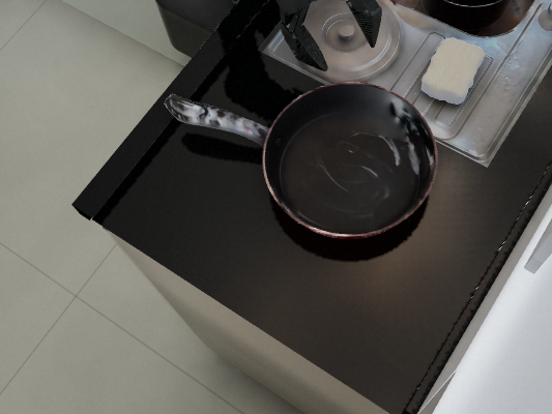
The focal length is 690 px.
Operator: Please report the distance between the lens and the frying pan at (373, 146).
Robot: It's about 1088 millimeters away.
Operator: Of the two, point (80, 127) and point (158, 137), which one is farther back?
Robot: Point (80, 127) is deeper.
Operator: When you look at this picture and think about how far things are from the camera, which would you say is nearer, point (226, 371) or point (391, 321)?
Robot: It looks like point (391, 321) is nearer.
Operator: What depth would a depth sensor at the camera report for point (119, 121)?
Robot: I'd say 2214 millimeters.
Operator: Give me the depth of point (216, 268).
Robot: That's 1033 millimeters.
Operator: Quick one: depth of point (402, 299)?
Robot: Roughly 991 millimeters.
